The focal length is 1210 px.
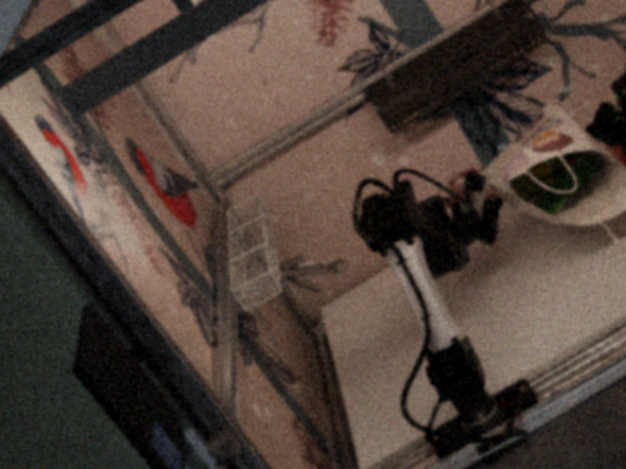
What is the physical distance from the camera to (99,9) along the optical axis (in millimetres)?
1519

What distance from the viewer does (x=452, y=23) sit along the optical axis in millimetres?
2665

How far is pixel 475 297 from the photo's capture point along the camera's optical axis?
2491 mm

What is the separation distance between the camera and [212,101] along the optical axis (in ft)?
8.728

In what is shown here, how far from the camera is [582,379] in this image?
6.703 ft

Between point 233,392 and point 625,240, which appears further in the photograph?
point 625,240

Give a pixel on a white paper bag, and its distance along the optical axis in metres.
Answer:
(595,203), 2.376 metres

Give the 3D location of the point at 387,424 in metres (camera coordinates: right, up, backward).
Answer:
(0.140, -0.359, -2.285)

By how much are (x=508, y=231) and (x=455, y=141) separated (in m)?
0.261

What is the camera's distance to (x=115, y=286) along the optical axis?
1654 millimetres

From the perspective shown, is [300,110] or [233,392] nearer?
[233,392]

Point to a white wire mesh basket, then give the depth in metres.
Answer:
(238, 281), 2.332 metres

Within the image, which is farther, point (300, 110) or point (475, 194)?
point (300, 110)

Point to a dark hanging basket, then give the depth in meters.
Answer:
[519, 11], 2.602 meters

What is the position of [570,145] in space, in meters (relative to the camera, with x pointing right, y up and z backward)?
(0.484, 0.167, -2.244)

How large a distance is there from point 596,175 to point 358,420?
0.685m

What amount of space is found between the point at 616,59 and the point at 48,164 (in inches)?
57.49

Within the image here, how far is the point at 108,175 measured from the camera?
2065 mm

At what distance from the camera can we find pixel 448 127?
2.751 metres

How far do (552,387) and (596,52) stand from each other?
3.154ft
